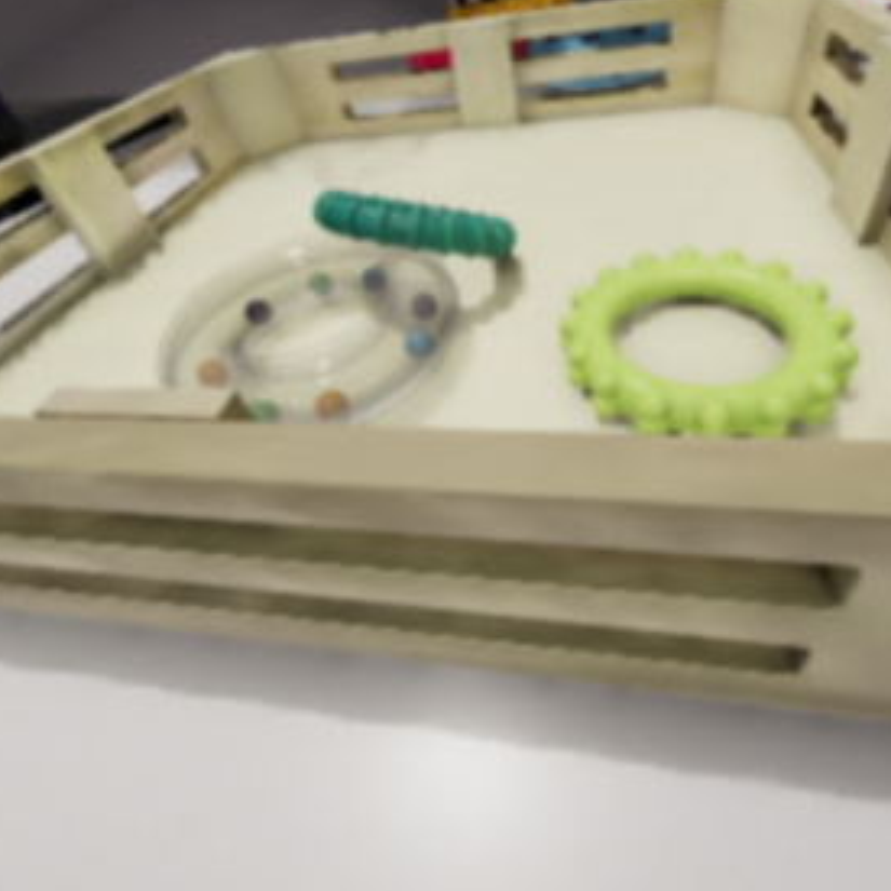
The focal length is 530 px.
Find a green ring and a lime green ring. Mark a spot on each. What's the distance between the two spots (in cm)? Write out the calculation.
Green ring: pixel (419, 234), depth ~ 14.2 cm
Lime green ring: pixel (707, 406), depth ~ 10.6 cm
Difference in the image plane ~ 7.7 cm
Depth difference = 14.2 - 10.6 = 3.6 cm
Straight-line distance = sqrt(difference in the image plane**2 + depth difference**2) = sqrt(7.7**2 + 3.6**2) = 8.5 cm
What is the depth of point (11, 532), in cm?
8.3
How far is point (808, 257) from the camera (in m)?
0.160
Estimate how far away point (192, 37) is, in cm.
121.2
